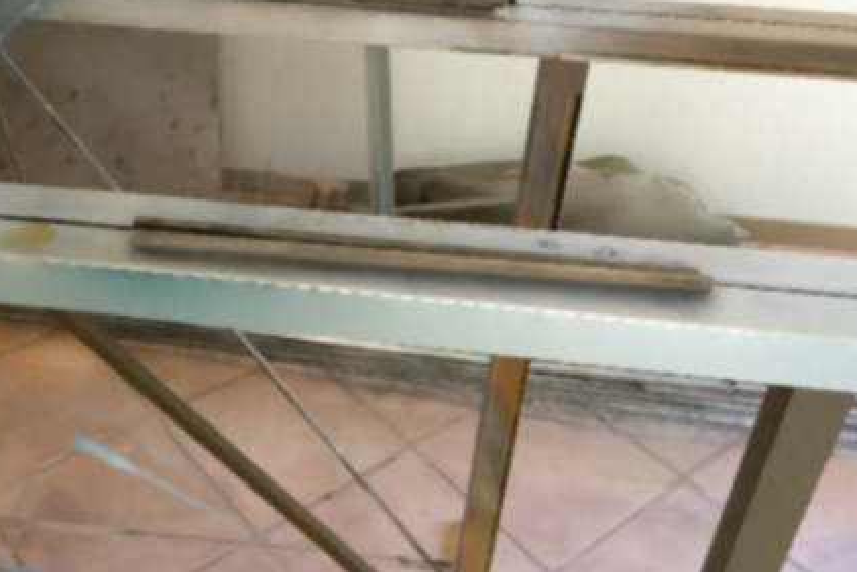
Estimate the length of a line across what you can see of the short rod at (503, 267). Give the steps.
True size: about 27.5 cm
Edge pixels: (128, 238), (712, 284)
Size in pixels = sqrt((712 - 128)^2 + (284 - 238)^2) = 586 px
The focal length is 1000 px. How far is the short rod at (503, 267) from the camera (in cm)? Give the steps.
Distance from the camera = focal length * true size / size in pixels = 1000 * 27.5 / 586 = 46.9 cm
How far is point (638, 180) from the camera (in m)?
1.972
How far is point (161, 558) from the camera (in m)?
1.465
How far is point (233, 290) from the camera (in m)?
0.477
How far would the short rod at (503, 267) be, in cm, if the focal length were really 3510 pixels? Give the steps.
Distance from the camera = focal length * true size / size in pixels = 3510 * 27.5 / 586 = 164.7 cm
